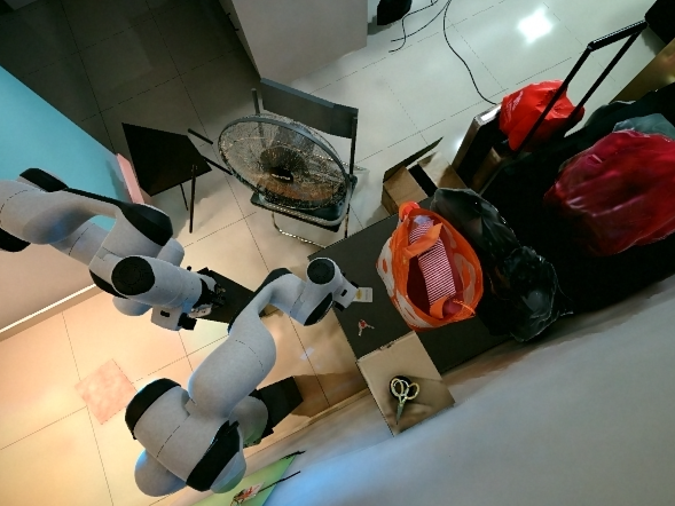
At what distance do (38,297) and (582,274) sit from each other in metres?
2.41

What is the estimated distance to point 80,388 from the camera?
1876 mm

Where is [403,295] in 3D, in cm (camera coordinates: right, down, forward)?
(19.0, 12.3, 98.2)

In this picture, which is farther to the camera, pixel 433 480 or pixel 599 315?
pixel 599 315

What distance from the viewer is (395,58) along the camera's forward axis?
91.14 inches

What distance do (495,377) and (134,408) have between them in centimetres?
78.3

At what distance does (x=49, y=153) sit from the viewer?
1.49 meters

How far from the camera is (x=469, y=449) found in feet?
1.73

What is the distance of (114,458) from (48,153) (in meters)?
1.54

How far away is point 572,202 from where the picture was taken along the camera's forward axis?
34.87 inches

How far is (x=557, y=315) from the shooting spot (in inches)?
35.91

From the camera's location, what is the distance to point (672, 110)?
107.4cm

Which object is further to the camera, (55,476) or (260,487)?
(55,476)

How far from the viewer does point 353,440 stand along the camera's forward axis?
934 mm

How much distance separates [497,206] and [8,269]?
203.4 cm

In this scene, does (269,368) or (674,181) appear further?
(674,181)

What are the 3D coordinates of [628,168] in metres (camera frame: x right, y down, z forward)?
(0.657, -0.190, 0.786)
